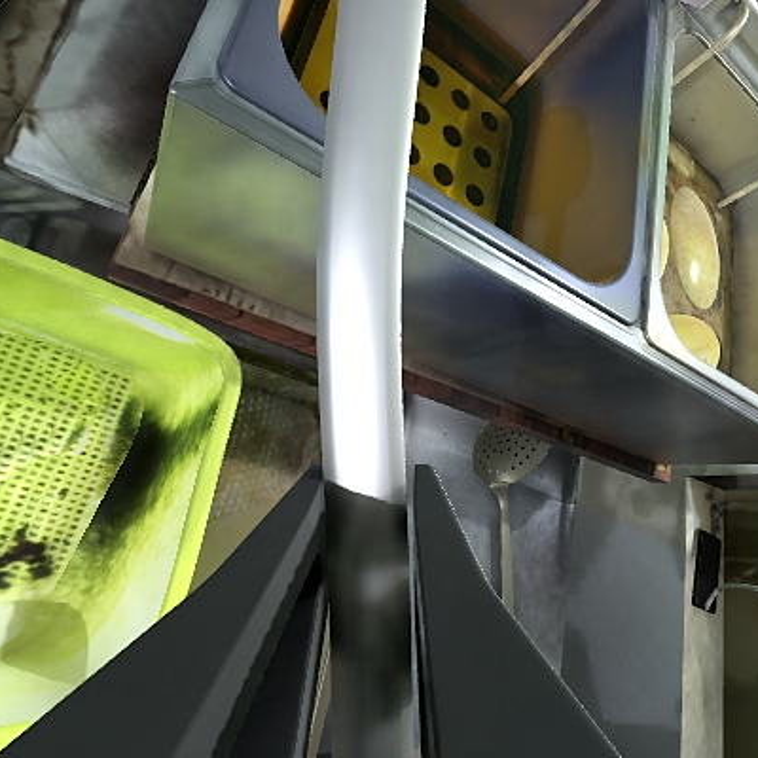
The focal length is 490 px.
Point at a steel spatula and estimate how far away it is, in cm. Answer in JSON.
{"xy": [353, 391], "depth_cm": 7.9}
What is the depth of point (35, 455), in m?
0.363
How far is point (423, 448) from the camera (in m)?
0.548
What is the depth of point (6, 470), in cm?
35.3
